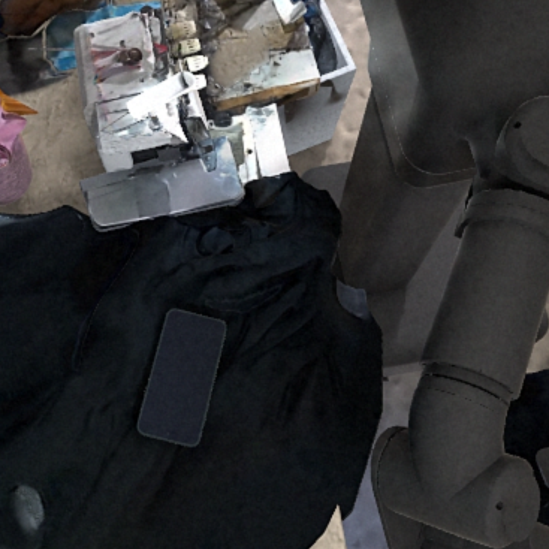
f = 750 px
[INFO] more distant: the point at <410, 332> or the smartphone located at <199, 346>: the point at <410, 332>
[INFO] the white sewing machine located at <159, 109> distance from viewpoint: 92.8 centimetres
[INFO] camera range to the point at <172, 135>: 93.2 centimetres
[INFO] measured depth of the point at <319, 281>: 103.2 centimetres
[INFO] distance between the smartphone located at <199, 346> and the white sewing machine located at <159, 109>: 30.0 centimetres
